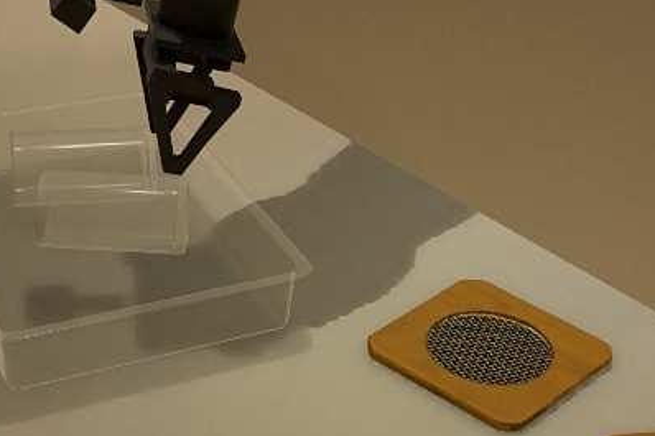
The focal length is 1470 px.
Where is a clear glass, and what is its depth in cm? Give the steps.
Location: (86, 199)
Endpoints: (34, 207), (189, 216)
Apparent size = √((189 − 34)² + (216 − 207)²) = 155 px
Real size ≈ 12.1 cm
Depth = focal length × real size ÷ apparent size = 1470 × 12.1 ÷ 155 = 114.8 cm
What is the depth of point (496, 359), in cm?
111.5
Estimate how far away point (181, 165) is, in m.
1.084
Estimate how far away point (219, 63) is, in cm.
108.7
